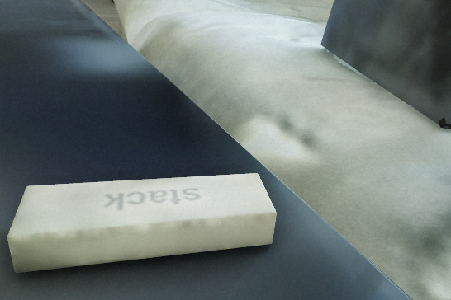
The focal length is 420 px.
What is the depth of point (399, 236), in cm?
24.6
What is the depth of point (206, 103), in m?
0.445
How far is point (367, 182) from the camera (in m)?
0.286
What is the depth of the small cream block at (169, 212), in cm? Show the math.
Real size ≈ 7.6 cm
Endpoints: (9, 231), (270, 201)
Apparent size = √((270 − 9)² + (231 − 201)²) = 263 px
Depth = focal length × real size / apparent size = 420 × 7.6 / 263 = 12.1 cm
